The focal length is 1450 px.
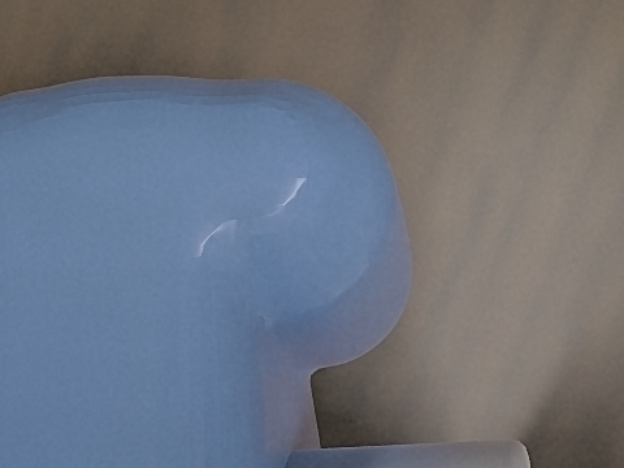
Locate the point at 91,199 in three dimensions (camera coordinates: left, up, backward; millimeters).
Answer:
(15, 2, -96)

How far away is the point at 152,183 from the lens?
3.76 inches

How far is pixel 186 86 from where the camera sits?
10.0cm

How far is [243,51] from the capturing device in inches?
5.83

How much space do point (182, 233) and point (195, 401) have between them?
0.43 inches

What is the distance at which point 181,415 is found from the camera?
92 mm

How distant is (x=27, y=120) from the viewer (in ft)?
0.32

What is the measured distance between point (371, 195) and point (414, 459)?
2.0 centimetres

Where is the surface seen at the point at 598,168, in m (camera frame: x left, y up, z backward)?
(-0.030, 0.007, -0.153)

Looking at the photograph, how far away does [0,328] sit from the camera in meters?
0.10

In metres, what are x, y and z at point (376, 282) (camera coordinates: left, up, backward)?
(-0.005, -0.004, -0.105)

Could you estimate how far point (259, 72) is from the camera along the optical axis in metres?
0.15

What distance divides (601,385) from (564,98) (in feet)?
0.10

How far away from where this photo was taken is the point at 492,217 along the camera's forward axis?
0.15m

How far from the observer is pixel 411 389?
0.15 metres
